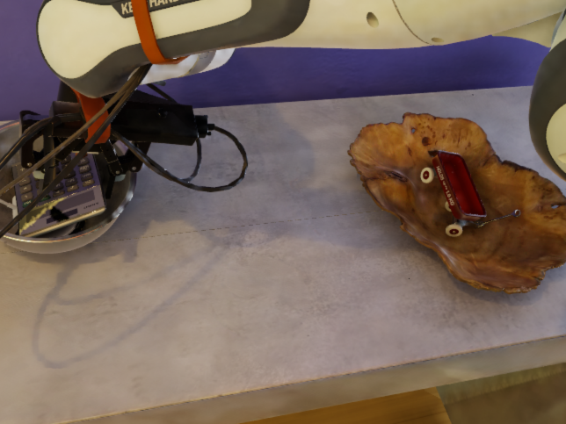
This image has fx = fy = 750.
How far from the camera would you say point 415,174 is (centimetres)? Approx. 103.3cm.
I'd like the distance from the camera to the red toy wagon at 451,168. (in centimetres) Approx. 101.6cm.
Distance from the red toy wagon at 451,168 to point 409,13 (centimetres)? Approx. 57.2cm.
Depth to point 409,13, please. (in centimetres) Approx. 46.8cm.
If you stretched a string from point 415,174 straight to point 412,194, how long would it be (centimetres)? Approx. 4.9cm.
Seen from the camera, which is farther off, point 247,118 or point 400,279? Point 247,118.
